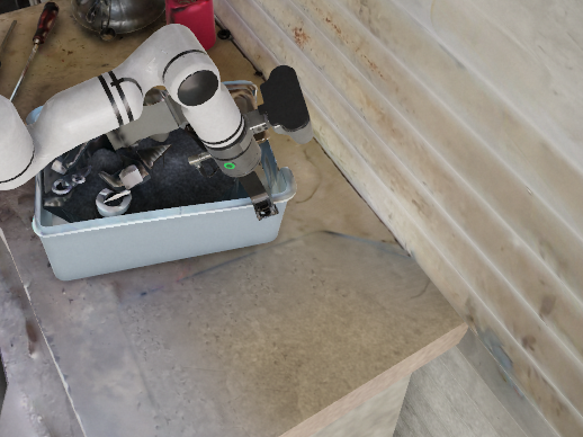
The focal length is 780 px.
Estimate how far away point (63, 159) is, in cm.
117.5
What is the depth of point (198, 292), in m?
1.11
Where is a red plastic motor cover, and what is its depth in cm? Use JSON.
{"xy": [188, 15], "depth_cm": 143.0}
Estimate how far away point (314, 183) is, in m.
1.25
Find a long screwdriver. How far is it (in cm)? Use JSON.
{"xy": [45, 23], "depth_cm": 151.7}
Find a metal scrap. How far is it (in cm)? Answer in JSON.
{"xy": [128, 171], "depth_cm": 108.3}
